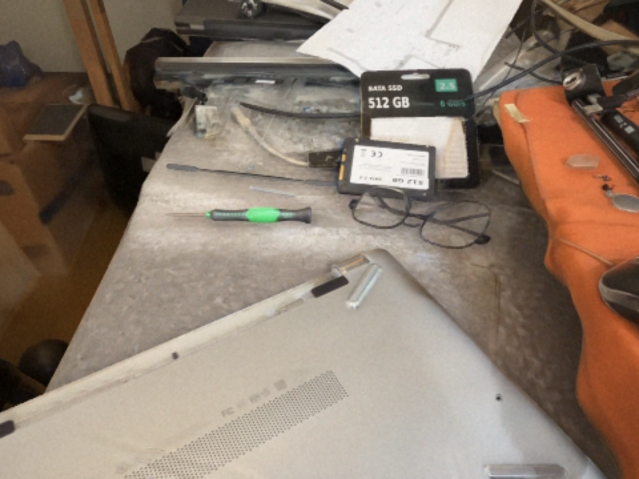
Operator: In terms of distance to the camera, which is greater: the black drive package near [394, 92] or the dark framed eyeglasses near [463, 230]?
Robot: The black drive package
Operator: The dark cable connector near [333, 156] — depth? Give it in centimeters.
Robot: 53.4 cm
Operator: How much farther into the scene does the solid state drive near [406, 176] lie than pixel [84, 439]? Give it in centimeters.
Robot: 20.5 cm
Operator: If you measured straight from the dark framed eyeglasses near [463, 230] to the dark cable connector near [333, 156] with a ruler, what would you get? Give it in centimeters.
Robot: 16.9 cm
